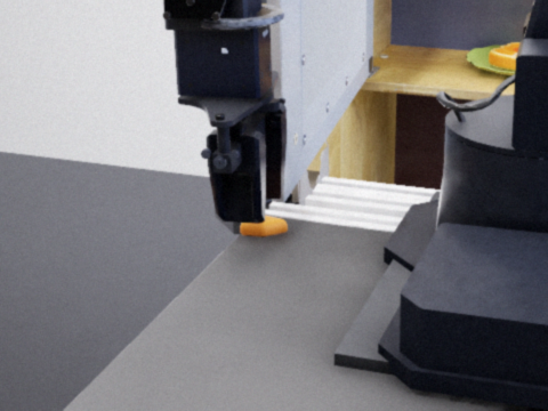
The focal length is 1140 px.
- Depth check: is the spot at pixel x=55, y=336 in front of the spot at pixel x=537, y=402 from the camera's point of view?
- no
- What is the direct line distance between the spot at pixel x=155, y=329 and the spot at pixel x=419, y=373?
- ~13.3 cm
- what depth is the spot at pixel x=460, y=41 at
- ~107.7 cm
- Next, the distance between the spot at pixel x=537, y=402 and the spot at pixel x=391, y=276.
- ~13.0 cm
